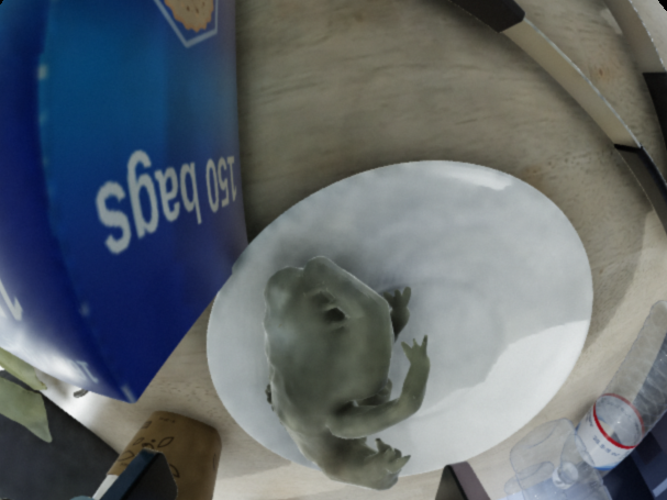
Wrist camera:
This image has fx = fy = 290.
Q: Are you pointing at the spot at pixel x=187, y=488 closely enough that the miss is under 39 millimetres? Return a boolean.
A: False
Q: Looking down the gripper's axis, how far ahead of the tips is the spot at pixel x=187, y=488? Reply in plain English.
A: 26 millimetres in the pointing direction.
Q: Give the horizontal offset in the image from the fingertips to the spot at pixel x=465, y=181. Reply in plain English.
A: Should be 50 millimetres to the right.
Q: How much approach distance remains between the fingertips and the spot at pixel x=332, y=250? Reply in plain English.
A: Around 23 millimetres to go.
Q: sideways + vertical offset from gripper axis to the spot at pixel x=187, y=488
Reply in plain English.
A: The in-plane displacement from the gripper axis to the spot at pixel x=187, y=488 amounts to 71 millimetres to the left and 65 millimetres down.
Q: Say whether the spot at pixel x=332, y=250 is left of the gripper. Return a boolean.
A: False
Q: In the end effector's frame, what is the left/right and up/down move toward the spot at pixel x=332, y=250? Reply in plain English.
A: The gripper should go 10 millimetres to the right and 68 millimetres up.
